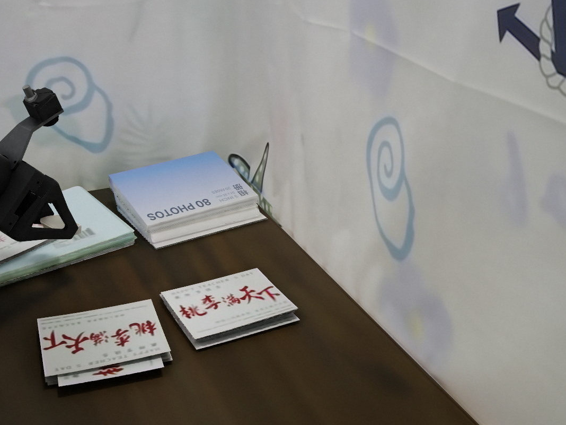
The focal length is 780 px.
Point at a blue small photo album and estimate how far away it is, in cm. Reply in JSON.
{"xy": [223, 189], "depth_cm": 99.4}
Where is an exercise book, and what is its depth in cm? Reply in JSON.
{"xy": [74, 261], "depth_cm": 87.2}
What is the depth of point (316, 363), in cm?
72.0
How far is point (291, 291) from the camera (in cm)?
83.2
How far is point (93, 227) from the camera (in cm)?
91.8
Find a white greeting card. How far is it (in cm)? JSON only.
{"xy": [69, 349], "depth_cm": 70.9}
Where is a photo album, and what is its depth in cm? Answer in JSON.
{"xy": [238, 214], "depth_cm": 97.4}
